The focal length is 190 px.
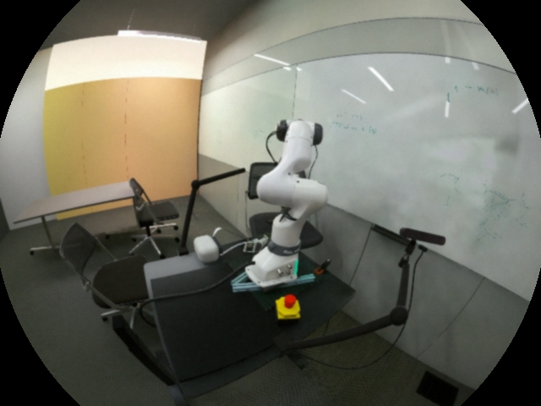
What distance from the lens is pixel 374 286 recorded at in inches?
48.26

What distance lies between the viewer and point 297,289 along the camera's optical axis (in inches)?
27.62

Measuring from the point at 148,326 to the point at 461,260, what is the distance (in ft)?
7.427

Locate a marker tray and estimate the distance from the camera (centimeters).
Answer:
(385, 231), 112.1 centimeters

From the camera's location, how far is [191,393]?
28.2cm

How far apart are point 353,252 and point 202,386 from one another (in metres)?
1.334

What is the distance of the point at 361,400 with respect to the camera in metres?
0.674

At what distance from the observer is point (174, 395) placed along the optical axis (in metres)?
0.613

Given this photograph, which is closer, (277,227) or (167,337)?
(167,337)

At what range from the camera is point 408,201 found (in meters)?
0.974

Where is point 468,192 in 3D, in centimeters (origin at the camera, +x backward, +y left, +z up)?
(-65.0, -109.5, 5.8)

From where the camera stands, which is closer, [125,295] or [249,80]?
[125,295]

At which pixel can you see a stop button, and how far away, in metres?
(289, 312), 0.537 metres

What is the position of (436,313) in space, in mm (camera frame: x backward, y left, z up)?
(-809, -1149, -763)

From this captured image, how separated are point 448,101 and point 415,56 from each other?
35.4cm

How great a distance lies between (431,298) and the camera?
856mm

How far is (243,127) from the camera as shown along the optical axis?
2.269 meters

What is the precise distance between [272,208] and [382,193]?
3.929 feet

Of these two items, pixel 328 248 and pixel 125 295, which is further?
pixel 328 248
